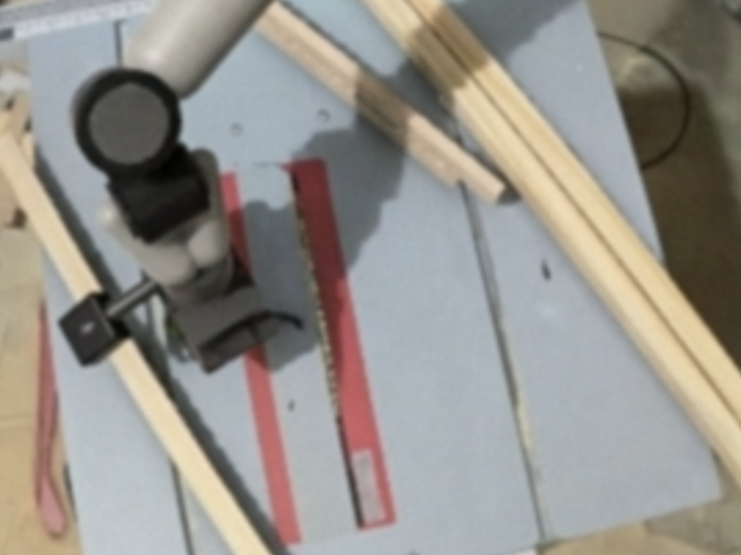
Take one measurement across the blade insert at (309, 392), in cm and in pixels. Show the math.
Actual size ≈ 33.5 cm
Edge pixels: (263, 163), (338, 535)
Apparent size = √((338 − 263)² + (535 − 163)²) = 379 px
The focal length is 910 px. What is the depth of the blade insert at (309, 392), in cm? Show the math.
Distance from the camera = focal length × actual size ÷ apparent size = 910 × 33.5 ÷ 379 = 80.4 cm
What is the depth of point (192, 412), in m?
0.748
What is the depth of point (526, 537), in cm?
76.3
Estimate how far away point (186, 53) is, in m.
0.496
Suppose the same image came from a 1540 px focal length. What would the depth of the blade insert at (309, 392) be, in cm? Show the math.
Distance from the camera = focal length × actual size ÷ apparent size = 1540 × 33.5 ÷ 379 = 136.1 cm
